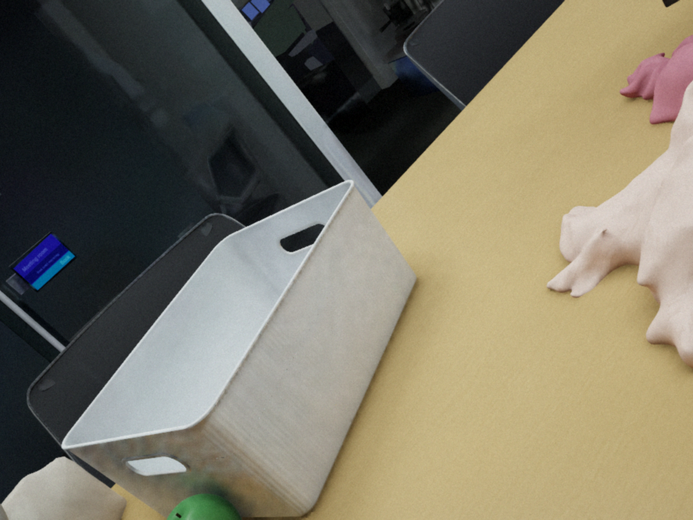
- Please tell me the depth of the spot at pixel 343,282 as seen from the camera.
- ~76.9 cm.
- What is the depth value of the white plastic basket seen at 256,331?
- ~101.3 cm.
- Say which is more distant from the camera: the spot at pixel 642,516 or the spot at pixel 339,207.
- The spot at pixel 339,207.
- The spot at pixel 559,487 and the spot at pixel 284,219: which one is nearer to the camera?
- The spot at pixel 559,487.
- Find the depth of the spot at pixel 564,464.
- ~51.3 cm.
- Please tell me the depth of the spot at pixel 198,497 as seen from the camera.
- ~67.2 cm.
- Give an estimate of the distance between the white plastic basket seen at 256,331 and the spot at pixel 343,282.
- ~28.9 cm.
